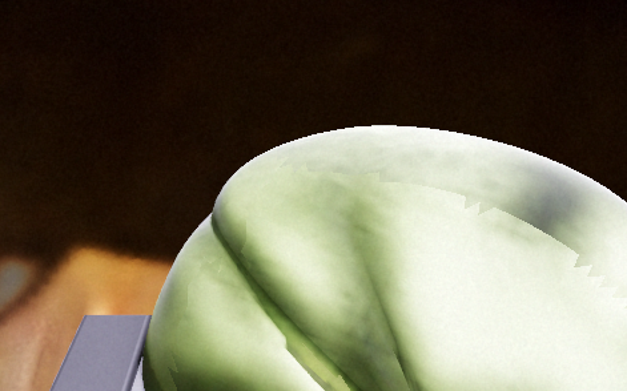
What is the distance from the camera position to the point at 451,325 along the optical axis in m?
0.10

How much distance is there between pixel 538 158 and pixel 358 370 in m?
0.03

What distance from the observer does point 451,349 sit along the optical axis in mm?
97

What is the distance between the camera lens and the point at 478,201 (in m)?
0.10

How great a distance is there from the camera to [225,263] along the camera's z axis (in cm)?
10.9

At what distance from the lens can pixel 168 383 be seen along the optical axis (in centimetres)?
10.7

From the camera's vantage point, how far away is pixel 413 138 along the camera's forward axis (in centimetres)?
11.6

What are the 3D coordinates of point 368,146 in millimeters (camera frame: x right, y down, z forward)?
(5, -4, 113)

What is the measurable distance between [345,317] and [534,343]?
0.050 ft

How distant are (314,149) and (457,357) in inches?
0.99

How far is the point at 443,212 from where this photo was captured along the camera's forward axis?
103 mm

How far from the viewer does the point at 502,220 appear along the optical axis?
10.3 centimetres

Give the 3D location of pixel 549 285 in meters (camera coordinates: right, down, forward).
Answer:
(0.019, 0.007, 0.100)

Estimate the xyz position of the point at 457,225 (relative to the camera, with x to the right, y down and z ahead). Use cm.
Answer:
(1.2, 0.2, 10.2)

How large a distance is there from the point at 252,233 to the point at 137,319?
0.02 metres

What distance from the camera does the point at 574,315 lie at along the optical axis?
0.10 meters
